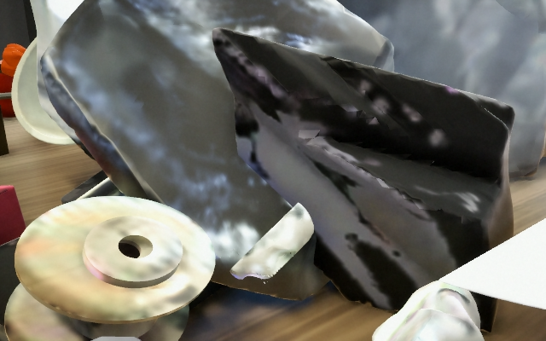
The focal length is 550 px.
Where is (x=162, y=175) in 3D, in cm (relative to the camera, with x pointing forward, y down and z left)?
(20.8, 0.2, 4.2)

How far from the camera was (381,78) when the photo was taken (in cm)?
19.9

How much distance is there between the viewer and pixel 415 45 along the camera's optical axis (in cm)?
29.9

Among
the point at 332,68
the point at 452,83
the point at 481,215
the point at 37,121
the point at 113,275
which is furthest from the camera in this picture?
the point at 37,121

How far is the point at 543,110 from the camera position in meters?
0.322

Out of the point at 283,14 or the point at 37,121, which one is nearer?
the point at 283,14

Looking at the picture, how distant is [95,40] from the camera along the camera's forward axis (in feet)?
0.728

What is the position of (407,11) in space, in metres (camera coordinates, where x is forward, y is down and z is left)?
(0.290, -0.084, -0.071)

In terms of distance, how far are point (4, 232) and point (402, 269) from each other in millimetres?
190

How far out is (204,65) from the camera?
22.9cm

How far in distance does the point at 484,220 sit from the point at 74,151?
0.337m

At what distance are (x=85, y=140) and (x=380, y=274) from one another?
124 mm

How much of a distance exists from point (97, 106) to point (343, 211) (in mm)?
102

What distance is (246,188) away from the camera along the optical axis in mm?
212

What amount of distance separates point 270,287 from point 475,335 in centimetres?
8.7

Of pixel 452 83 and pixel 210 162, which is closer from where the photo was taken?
pixel 210 162

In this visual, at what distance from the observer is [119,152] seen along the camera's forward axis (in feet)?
0.679

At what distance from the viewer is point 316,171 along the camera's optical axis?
202 millimetres

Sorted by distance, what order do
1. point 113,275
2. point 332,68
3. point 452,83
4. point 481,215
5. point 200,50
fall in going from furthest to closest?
point 452,83
point 200,50
point 332,68
point 481,215
point 113,275

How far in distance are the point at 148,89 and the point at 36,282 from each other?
97 millimetres

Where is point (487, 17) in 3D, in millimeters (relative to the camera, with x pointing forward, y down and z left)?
(294, -82, -115)

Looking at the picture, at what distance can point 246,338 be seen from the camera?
0.645 ft
